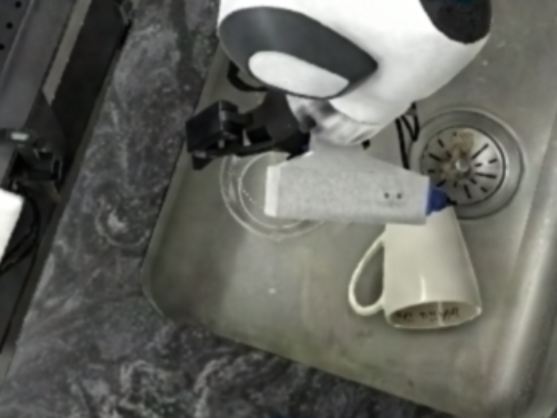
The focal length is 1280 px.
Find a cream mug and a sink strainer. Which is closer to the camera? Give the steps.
Cream mug: pixel (418, 268), depth ≈ 122.5 cm
Sink strainer: pixel (447, 162), depth ≈ 136.3 cm
Comparison: 122.5 < 136.3
Closer to the camera: cream mug
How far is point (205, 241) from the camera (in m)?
1.333
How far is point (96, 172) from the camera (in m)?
1.214
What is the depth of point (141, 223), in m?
1.197
